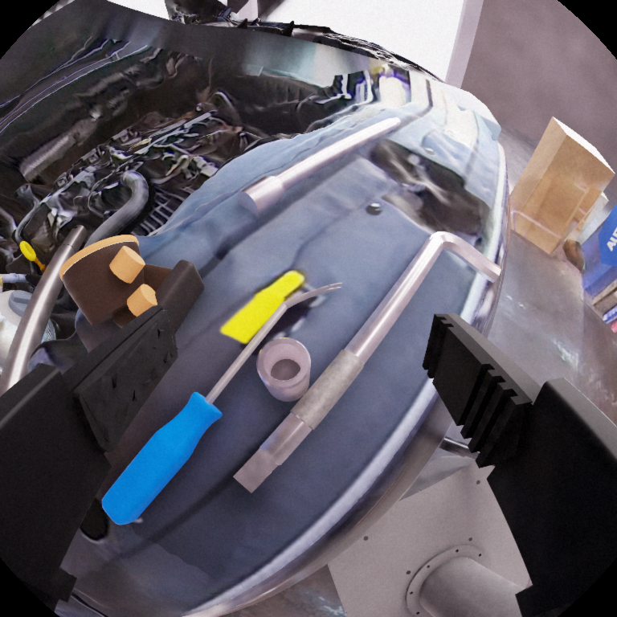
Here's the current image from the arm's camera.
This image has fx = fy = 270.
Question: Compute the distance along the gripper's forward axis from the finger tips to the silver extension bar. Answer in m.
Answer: 0.159 metres

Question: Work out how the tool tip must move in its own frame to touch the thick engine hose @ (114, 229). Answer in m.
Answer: Left by 0.264 metres, then up by 0.022 metres, then forward by 0.251 metres

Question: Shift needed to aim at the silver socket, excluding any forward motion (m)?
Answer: Left by 0.017 metres, then down by 0.049 metres

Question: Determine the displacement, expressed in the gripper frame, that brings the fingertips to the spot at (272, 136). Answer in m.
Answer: Left by 0.047 metres, then up by 0.126 metres, then forward by 0.303 metres

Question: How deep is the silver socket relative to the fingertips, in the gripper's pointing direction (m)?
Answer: 0.058 metres

